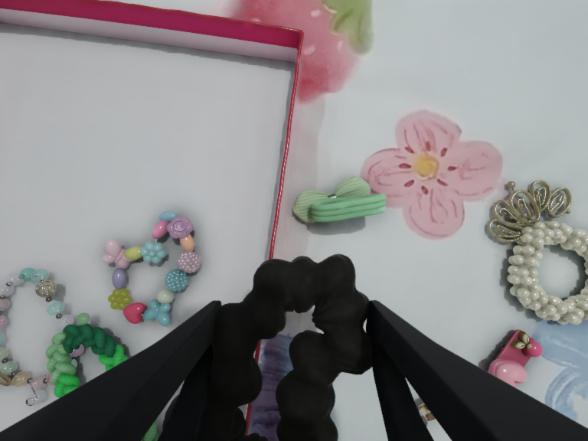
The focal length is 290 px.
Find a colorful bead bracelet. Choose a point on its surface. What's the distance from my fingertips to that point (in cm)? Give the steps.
Where the fingertips would meet: at (295, 314), depth: about 10.8 cm
Colorful bead bracelet: at (178, 227), depth: about 17.2 cm
Forward = object depth - fingertip depth = 17.2 - 10.8 = 6.4 cm
Right of the fingertips: about -6.8 cm
Down from the fingertips: about -3.0 cm
Total distance = sqrt(forward^2 + right^2 + down^2) = sqrt(6.4^2 + (-6.8)^2 + (-3.0)^2) = 9.8 cm
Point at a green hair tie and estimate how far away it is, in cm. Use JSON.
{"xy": [305, 207], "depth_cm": 18.0}
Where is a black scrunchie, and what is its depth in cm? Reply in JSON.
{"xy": [349, 306], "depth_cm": 10.1}
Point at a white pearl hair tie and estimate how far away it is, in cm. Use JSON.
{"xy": [540, 302], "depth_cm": 17.2}
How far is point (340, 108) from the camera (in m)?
0.197
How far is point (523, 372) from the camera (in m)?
0.168
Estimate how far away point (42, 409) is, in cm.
4.9
